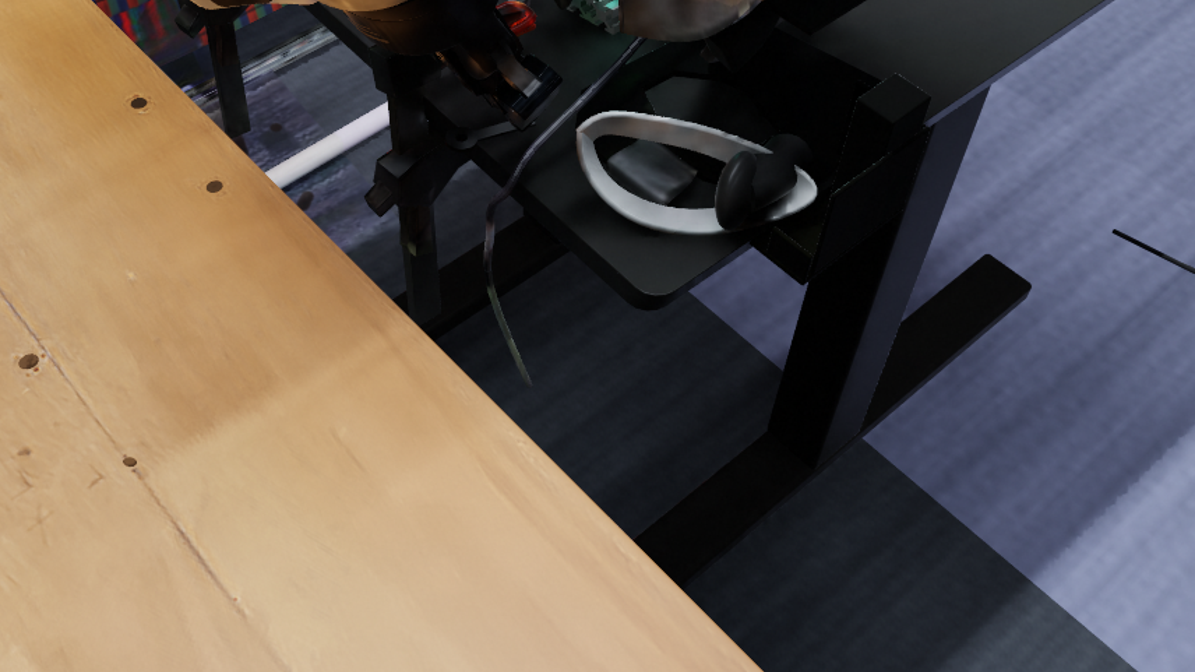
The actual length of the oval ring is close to 12.5 centimeters.
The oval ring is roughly 5.8 centimeters across.
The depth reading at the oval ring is 67.5 centimeters.
